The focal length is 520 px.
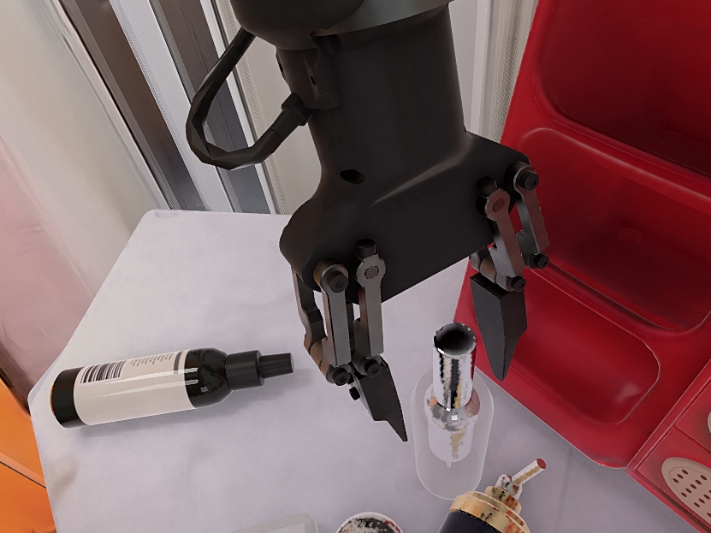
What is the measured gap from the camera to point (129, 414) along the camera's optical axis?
343 millimetres

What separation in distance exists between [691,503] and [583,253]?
7.10 inches

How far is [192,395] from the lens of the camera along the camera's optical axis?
0.34 metres

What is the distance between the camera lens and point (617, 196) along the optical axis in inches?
14.79

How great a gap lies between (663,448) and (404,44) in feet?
0.72

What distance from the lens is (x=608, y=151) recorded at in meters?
0.22

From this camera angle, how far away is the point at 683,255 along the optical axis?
368 millimetres

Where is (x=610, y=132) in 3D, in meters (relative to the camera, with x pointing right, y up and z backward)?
(0.145, 0.077, -0.301)

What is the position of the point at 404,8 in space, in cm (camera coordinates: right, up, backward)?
(1.1, 5.9, -11.9)

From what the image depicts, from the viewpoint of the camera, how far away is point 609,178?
0.35 metres

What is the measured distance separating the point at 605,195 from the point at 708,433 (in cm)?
19.0

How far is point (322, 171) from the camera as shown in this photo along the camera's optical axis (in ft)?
0.56

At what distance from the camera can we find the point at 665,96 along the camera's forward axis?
1.031 feet

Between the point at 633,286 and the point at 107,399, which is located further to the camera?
the point at 633,286

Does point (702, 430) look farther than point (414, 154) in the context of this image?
Yes

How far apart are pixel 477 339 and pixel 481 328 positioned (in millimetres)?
87

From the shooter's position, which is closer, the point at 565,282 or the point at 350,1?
the point at 350,1
